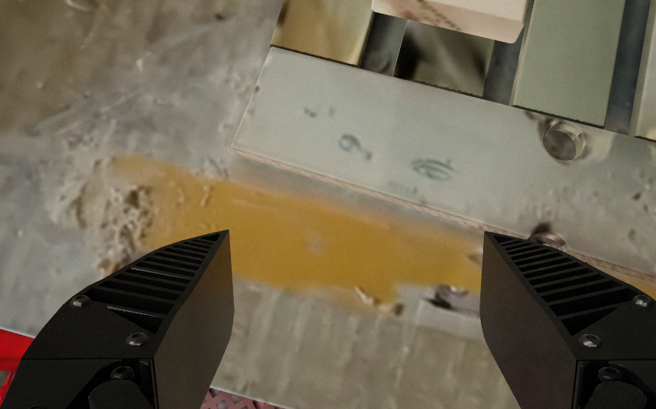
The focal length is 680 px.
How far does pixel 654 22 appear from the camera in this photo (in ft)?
1.146

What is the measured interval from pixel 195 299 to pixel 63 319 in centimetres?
2.6

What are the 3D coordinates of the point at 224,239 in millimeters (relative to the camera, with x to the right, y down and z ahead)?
(-25, 9, 165)

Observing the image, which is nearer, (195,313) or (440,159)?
(195,313)

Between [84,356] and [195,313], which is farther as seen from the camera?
[195,313]

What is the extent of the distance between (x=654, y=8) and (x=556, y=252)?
25.9 centimetres

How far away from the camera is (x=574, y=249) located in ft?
1.045

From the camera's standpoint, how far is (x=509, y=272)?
14.8 cm

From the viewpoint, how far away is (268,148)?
1.088 ft

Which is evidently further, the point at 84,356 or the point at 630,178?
the point at 630,178

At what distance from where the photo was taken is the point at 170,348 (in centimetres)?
12.3

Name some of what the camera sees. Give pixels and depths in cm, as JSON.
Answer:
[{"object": "block", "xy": [576, 18], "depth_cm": 34.9}]

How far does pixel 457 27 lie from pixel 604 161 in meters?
0.153

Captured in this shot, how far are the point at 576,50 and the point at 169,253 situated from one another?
267 mm

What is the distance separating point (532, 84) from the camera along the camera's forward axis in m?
0.340

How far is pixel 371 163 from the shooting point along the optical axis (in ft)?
1.081

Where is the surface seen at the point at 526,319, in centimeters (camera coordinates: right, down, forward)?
(4.1, 2.4, 13.8)

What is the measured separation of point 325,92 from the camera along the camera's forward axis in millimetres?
339
